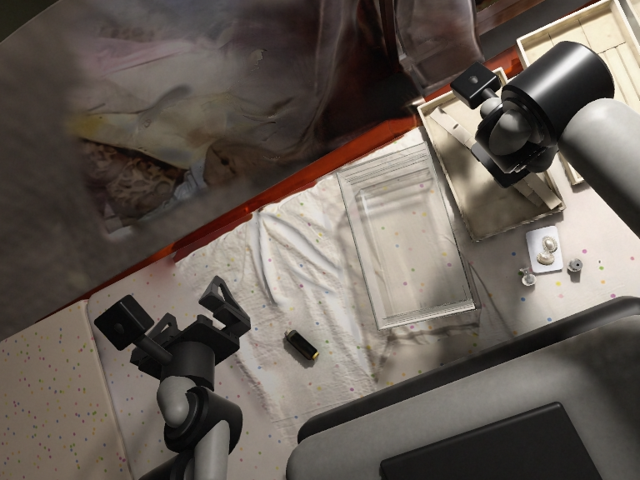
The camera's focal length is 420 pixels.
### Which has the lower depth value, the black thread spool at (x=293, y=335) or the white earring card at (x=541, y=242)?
the white earring card

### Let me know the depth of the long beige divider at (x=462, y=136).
approx. 632 millimetres

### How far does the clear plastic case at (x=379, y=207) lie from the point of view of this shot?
approx. 599 millimetres

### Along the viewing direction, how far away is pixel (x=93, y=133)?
approx. 1005 millimetres

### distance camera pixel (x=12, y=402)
approx. 929 millimetres

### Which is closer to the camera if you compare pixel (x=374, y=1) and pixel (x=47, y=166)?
pixel (x=374, y=1)

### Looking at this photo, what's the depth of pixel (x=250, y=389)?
approx. 737 millimetres

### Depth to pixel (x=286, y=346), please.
approx. 718 millimetres

